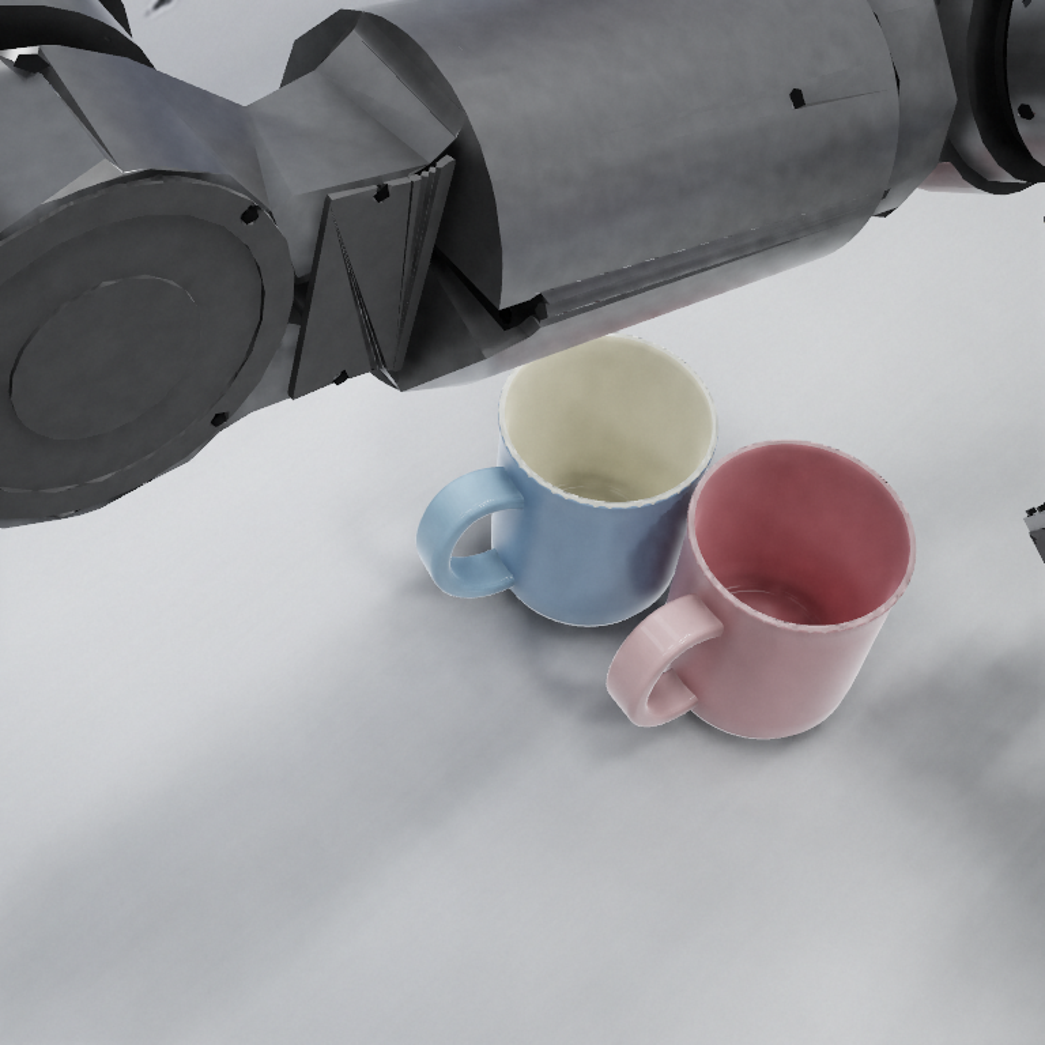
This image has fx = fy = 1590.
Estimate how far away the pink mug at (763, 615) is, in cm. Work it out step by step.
Physical span ≈ 11.4 cm
Endpoints: (711, 725), (842, 451)
Span in pixels = √((842 - 711)² + (725 - 451)²) = 304 px
Depth = focal length × physical span / span in pixels = 1590 × 11.4 / 304 = 59.6 cm
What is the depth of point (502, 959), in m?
0.562
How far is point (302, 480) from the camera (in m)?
0.670
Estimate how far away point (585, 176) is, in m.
0.281
